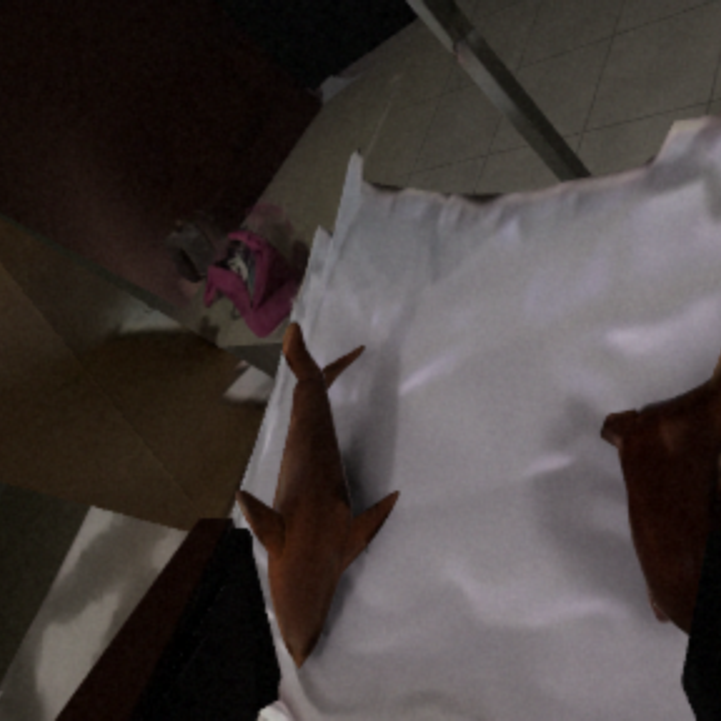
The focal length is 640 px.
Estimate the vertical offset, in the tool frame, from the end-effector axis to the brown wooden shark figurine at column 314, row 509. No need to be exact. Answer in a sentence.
The up/down move of the end effector in its own frame that lines it up with the brown wooden shark figurine at column 314, row 509 is 0.16 m down.
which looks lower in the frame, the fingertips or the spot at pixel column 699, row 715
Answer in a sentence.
The spot at pixel column 699, row 715 is lower in the frame.
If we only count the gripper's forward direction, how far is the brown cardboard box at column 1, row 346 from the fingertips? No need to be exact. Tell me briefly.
Around 0.31 m forward.
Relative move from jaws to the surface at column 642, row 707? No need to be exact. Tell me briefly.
0.08 m right, 0.18 m down and 0.14 m forward, gripper frame.
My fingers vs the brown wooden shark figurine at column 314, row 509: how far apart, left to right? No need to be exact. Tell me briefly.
Maybe 0.08 m left.
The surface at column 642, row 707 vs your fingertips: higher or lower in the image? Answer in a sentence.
The surface at column 642, row 707 is lower in the image.
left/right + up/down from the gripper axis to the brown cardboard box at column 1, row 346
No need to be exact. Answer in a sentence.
The sideways and vertical offset from the gripper's axis to the brown cardboard box at column 1, row 346 is 0.27 m left and 0.07 m down.
